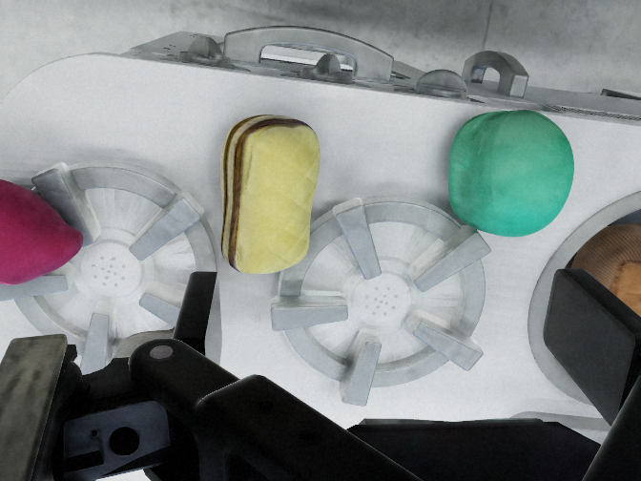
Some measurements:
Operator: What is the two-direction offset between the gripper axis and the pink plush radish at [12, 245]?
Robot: Left 16.2 cm; down 4.6 cm.
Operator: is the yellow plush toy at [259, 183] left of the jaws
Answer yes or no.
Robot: Yes.
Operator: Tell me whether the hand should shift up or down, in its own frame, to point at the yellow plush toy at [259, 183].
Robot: Down.
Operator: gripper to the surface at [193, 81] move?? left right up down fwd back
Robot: Left 7.2 cm; up 2.8 cm; forward 20.5 cm.
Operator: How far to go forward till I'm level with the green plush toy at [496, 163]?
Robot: 15.6 cm.
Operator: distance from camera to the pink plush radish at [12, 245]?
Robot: 31.8 cm.
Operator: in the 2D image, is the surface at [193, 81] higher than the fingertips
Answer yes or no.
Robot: Yes.
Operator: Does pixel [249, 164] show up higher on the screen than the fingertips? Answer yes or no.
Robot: Yes.
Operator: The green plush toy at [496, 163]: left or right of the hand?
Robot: Right.
